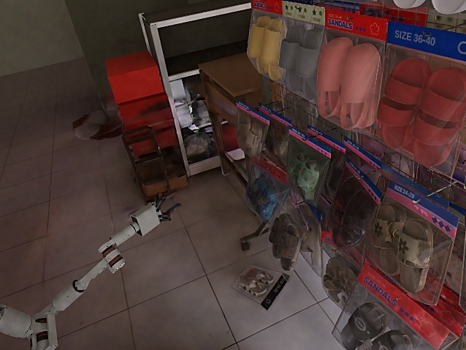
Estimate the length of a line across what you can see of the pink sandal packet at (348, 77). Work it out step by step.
Physical size ≈ 28.0 cm
Endpoints: (342, 127), (356, 13)
Size in pixels = √((356 − 342)² + (127 − 13)²) = 115 px
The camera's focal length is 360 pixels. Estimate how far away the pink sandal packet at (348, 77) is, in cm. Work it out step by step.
Distance = focal length × physical size ÷ size in pixels = 360 × 28.0 ÷ 115 = 87.7 cm
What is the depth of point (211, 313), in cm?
167.9
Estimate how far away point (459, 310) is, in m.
0.901
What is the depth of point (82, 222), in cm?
237.8
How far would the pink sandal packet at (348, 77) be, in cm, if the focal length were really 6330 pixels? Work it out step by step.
Distance = focal length × physical size ÷ size in pixels = 6330 × 28.0 ÷ 115 = 1541.2 cm
